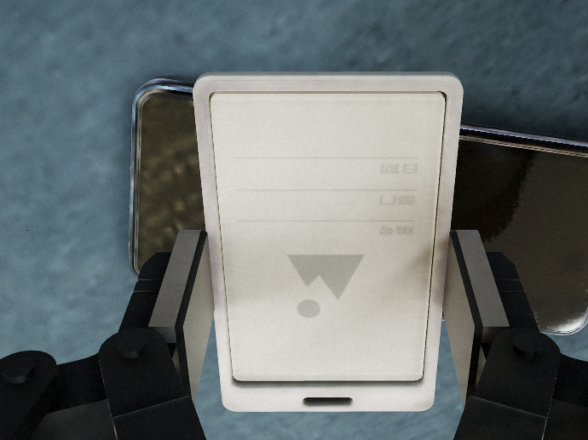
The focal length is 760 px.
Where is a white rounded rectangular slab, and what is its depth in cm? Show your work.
Location: (357, 222)
Edges: (208, 241), (448, 241)
Size in the image = 448 - 208 = 240 px
Real size: about 5.5 cm
Depth = focal length * real size / size in the image = 760 * 5.5 / 240 = 17.4 cm
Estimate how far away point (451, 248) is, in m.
0.169
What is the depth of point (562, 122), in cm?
24.0
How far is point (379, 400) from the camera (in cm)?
19.7
